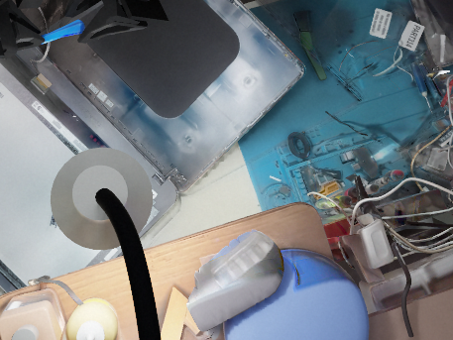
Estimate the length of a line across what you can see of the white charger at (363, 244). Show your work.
Physical size ≈ 5.3 cm
Opposite edges: (344, 250), (387, 237)
Size in pixels = √((387 - 344)² + (250 - 237)²) = 45 px
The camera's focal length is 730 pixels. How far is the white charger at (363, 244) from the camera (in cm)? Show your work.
Depth = focal length · physical size / size in pixels = 730 · 5.3 / 45 = 86.0 cm
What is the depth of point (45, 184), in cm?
96.8
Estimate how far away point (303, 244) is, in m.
0.793
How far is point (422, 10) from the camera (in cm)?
107.1
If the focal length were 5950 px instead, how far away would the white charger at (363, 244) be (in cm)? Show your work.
Depth = focal length · physical size / size in pixels = 5950 · 5.3 / 45 = 700.8 cm
